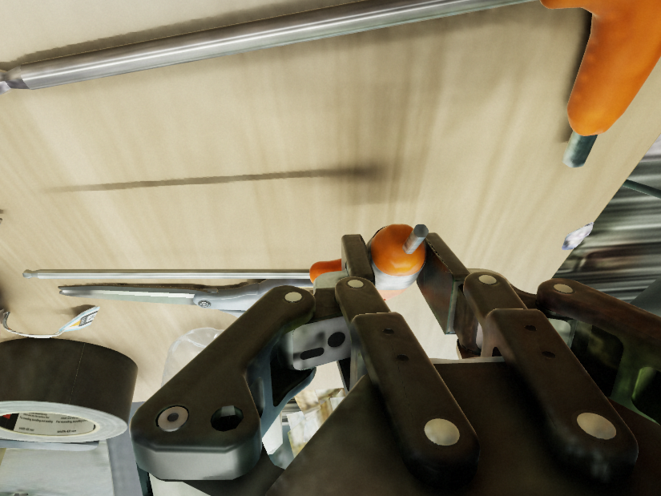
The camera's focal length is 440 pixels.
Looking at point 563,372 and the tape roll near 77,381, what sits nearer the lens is point 563,372.
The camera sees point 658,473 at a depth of 7 cm.
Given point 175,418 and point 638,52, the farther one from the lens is point 638,52.
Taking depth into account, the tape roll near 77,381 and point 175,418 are 31 cm apart.
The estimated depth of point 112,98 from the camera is 17 cm.
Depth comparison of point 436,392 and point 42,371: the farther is point 42,371.
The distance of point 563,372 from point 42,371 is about 36 cm.
